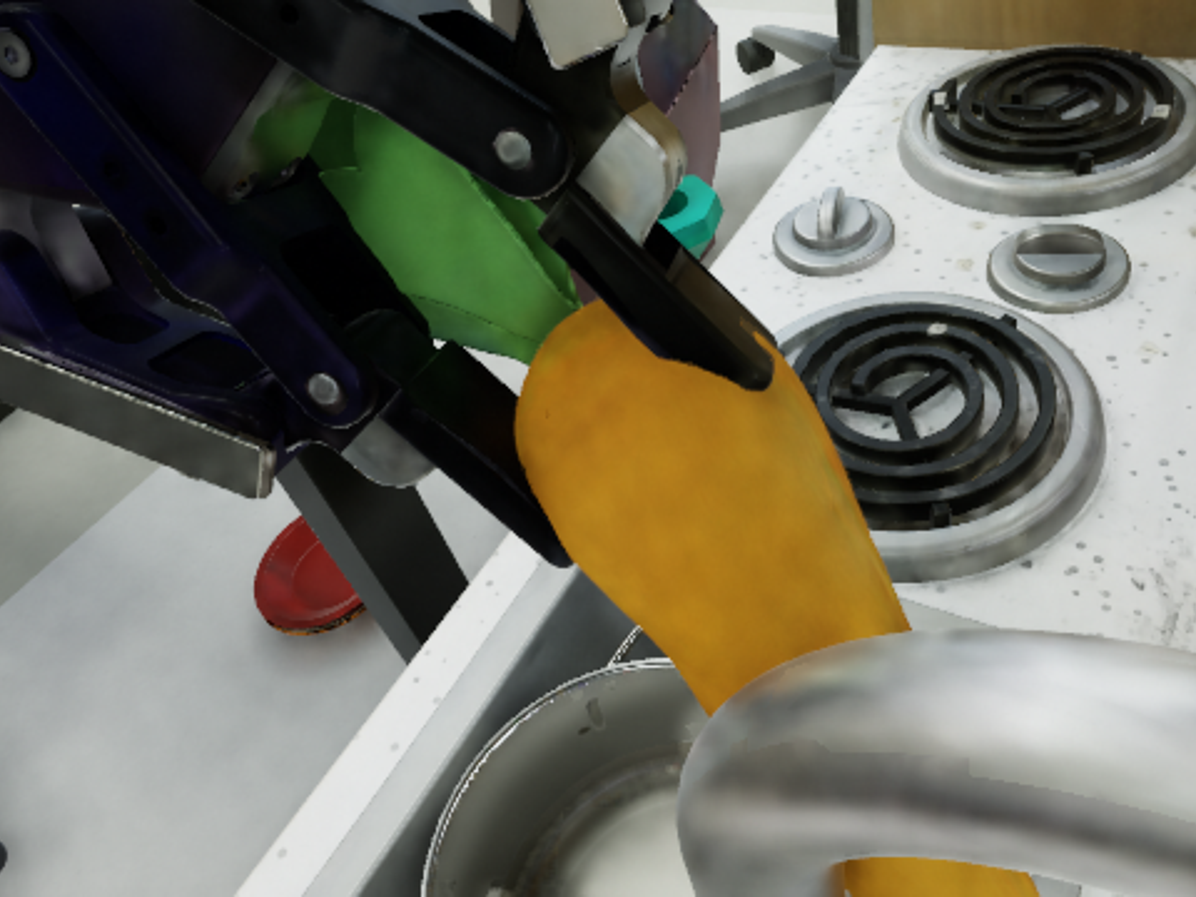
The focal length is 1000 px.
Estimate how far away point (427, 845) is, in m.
0.297
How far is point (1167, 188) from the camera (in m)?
0.423
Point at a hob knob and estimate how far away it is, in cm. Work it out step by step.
Position in the image: (1087, 250)
Edges: (1058, 224), (1058, 286)
Size in pixels = 286 - 224 = 62 px
Physical size ~ 2.4 cm
Depth = focal length * physical size / size in pixels = 1000 * 2.4 / 62 = 38.7 cm
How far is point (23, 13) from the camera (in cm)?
12.6
